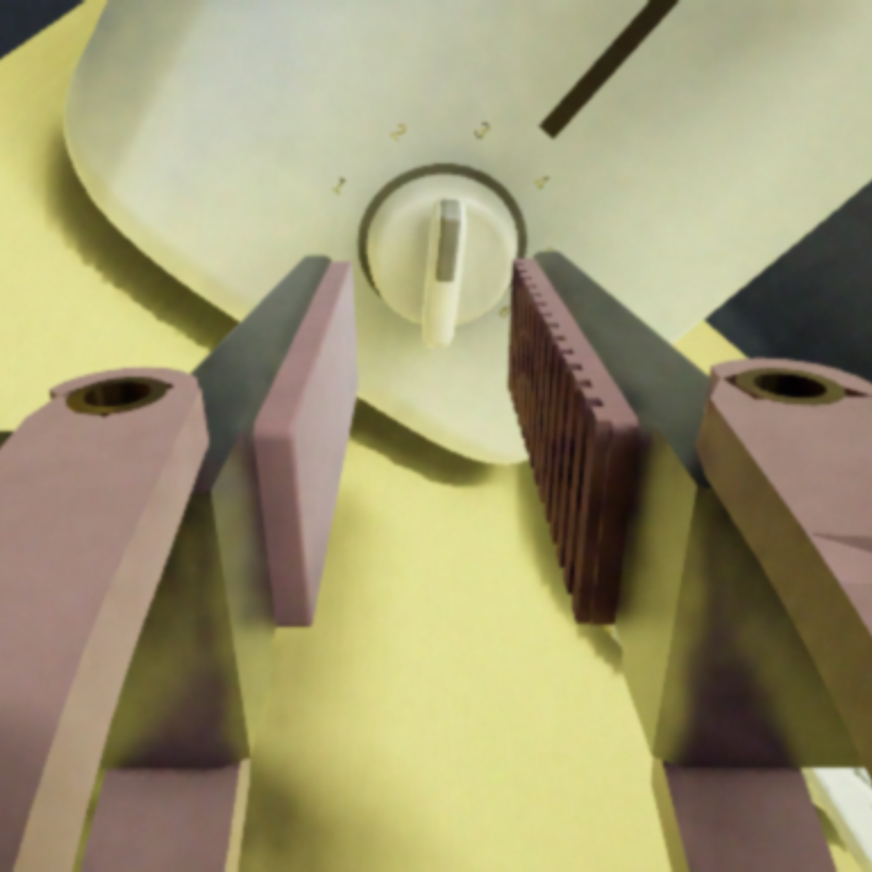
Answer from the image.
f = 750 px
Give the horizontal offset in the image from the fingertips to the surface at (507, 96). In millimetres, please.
Right: 11 millimeters

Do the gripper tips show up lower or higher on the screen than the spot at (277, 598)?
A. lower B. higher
B. higher

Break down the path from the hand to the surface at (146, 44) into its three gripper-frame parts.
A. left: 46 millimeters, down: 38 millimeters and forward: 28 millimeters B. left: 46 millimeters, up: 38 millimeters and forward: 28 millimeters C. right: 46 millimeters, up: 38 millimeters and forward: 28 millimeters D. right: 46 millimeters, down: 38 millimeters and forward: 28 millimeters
B. left: 46 millimeters, up: 38 millimeters and forward: 28 millimeters

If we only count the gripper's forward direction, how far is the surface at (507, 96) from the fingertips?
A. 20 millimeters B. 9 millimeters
A. 20 millimeters

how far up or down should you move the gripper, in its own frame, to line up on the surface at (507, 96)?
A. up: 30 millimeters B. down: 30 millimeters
A. up: 30 millimeters

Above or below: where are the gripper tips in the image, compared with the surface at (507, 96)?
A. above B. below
B. below

